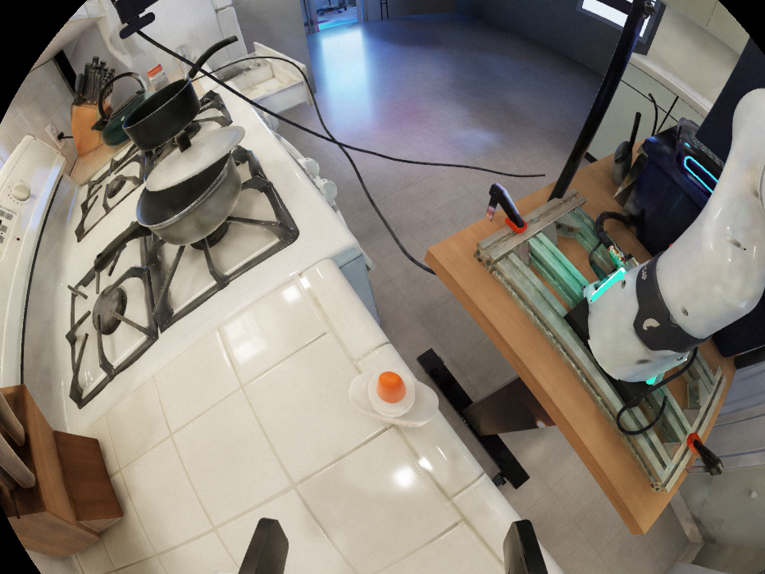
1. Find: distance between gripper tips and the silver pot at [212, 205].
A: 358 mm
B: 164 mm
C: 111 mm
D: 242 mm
A
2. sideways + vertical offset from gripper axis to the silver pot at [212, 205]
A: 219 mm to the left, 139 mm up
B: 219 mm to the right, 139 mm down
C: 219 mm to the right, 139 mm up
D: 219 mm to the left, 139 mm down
A
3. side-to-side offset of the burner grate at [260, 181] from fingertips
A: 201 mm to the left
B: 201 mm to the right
A
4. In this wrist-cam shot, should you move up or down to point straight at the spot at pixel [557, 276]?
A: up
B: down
A
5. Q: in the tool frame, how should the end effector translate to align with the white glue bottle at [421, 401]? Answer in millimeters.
14 mm to the right, 6 mm up
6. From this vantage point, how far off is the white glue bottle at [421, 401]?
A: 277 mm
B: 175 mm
B
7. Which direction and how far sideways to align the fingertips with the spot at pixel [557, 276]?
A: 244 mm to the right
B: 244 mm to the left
A
